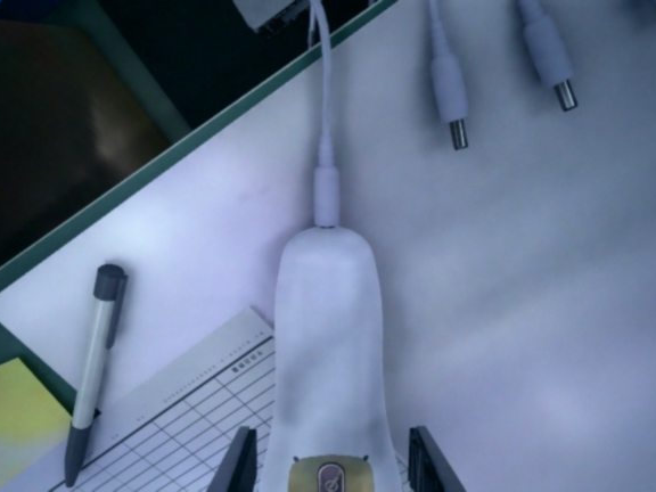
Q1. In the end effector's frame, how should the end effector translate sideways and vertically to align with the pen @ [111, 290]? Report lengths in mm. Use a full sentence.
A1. The alignment correction needed for the pen @ [111, 290] in the tool frame is 101 mm to the left and 59 mm up.

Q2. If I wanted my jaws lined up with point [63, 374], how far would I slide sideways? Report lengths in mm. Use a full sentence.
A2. Taken left-right from the claw, point [63, 374] is located 140 mm to the left.

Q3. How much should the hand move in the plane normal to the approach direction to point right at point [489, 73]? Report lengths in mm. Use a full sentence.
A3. The sideways and vertical offset from the gripper's axis to point [489, 73] is 62 mm to the right and 149 mm up.

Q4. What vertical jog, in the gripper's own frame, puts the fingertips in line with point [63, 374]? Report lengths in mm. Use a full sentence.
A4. The up/down offset of point [63, 374] from the tool axis, in the gripper's own frame, is 11 mm up.

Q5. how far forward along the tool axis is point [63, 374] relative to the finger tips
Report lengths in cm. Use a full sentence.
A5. The approach depth from the fingertips to point [63, 374] is about 5.9 cm.

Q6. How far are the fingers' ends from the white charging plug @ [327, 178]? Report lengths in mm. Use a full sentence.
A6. Right now, the white charging plug @ [327, 178] is 108 mm from the gripper tips.

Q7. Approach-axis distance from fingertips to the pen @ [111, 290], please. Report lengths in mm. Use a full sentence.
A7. The approach depth from the fingertips to the pen @ [111, 290] is about 31 mm.

